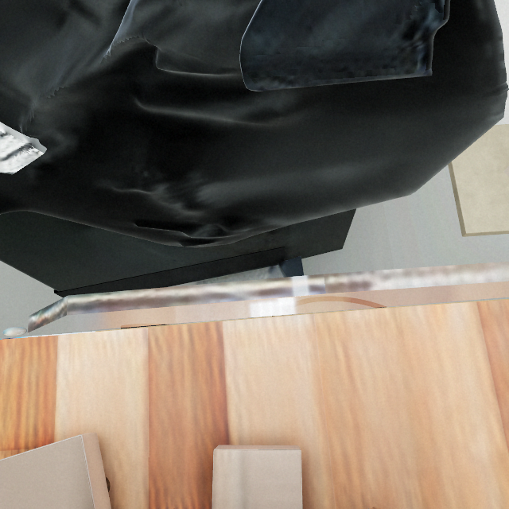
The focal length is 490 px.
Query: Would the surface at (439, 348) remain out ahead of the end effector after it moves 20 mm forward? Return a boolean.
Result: True
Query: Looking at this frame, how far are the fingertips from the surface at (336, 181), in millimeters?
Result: Around 322 mm.
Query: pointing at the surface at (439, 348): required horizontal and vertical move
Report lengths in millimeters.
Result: 59 mm to the right; 33 mm up.
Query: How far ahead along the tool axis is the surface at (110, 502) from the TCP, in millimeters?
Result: Around 13 mm.
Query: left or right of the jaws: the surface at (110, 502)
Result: Left.
